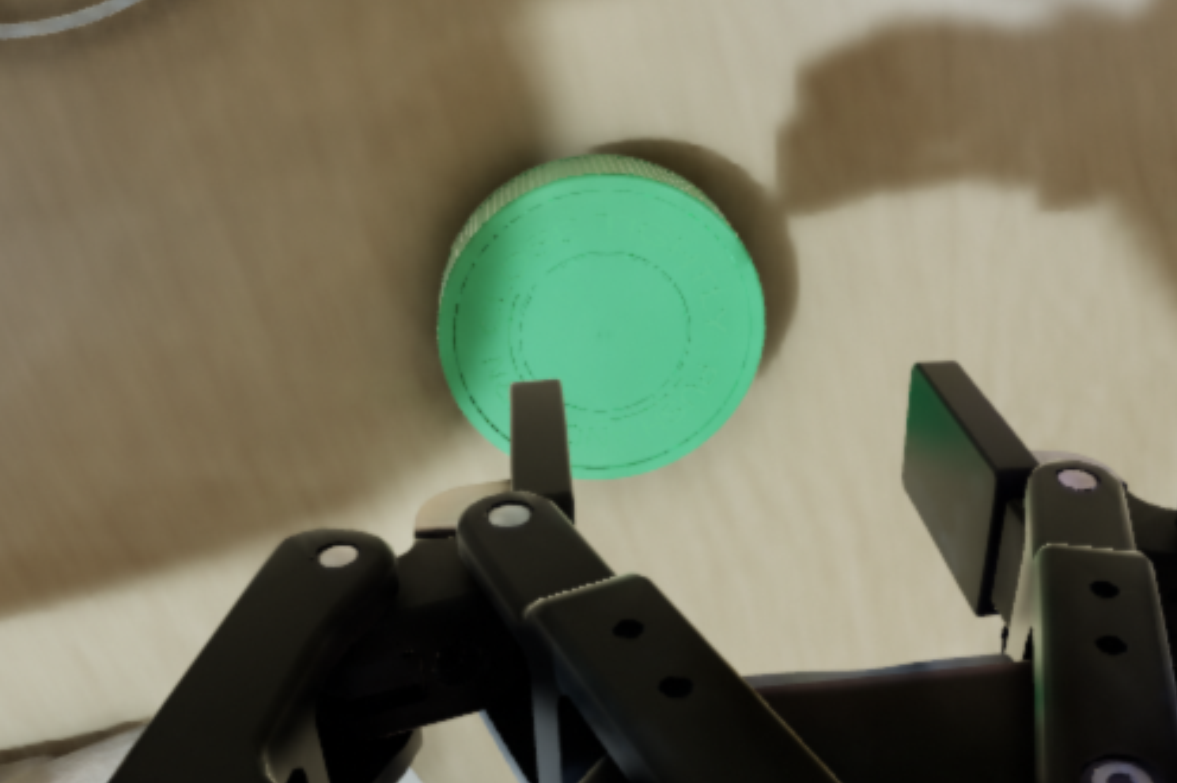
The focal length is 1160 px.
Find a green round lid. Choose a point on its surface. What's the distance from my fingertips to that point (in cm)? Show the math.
Where the fingertips would meet: pixel (733, 421), depth ≈ 17.5 cm
Green round lid: pixel (637, 342), depth ≈ 24.4 cm
Forward = object depth − fingertip depth = 24.4 − 17.5 = 6.9 cm
Right of the fingertips ≈ -1.2 cm
Down from the fingertips ≈ -2.0 cm
Distance = √(forward² + right² + down²) = √(6.9² + (-1.2)² + (-2.0)²) = 7.3 cm
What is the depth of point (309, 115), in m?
0.233
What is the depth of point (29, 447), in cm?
26.2
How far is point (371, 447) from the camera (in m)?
0.271
